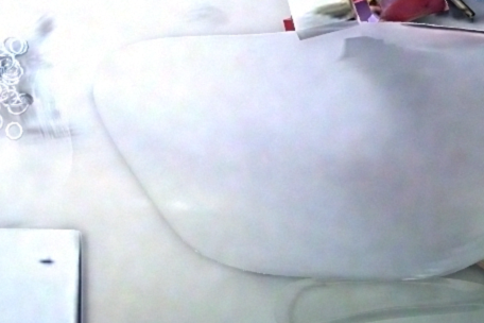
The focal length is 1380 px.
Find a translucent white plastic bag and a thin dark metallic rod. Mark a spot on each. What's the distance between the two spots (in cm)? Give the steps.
Translucent white plastic bag: at (333, 165), depth ≈ 110.2 cm
Thin dark metallic rod: at (457, 2), depth ≈ 119.1 cm
Offset in the image plane ≈ 18.4 cm
Depth offset = 119.1 - 110.2 = 8.9 cm
Distance = √(offset in the image plane² + depth offset²) = √(18.4² + 8.9²) = 20.4 cm
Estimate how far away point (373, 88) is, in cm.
110.2
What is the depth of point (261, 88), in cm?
117.3
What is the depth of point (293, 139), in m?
1.124
